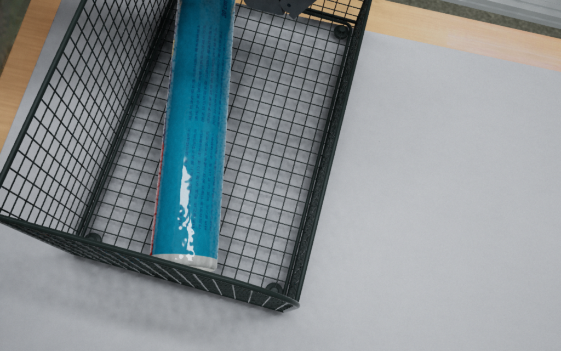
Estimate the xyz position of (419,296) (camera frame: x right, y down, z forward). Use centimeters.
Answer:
(13.2, 11.5, 46.8)

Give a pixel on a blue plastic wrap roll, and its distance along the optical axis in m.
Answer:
[195,181], 0.416 m

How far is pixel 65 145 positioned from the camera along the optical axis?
48.5 cm

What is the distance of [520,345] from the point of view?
0.462 metres

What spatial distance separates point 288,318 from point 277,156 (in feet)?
0.509

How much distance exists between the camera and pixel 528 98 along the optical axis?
1.776ft

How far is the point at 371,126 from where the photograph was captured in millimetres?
517

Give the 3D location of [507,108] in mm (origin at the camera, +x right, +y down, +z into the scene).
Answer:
(247, -73, 536)

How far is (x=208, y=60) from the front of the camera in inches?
17.79

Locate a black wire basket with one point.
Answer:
(84, 245)

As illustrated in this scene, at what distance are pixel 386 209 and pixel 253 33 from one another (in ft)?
0.777

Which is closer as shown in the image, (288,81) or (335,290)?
(335,290)

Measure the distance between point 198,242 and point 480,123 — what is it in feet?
1.073

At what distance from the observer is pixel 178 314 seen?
446 mm

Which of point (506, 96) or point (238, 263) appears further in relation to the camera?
point (506, 96)

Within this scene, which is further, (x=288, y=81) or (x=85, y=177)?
(x=288, y=81)

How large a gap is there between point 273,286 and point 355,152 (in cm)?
15.9

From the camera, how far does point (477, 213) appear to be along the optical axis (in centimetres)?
49.7

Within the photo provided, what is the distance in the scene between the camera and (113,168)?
0.482 m
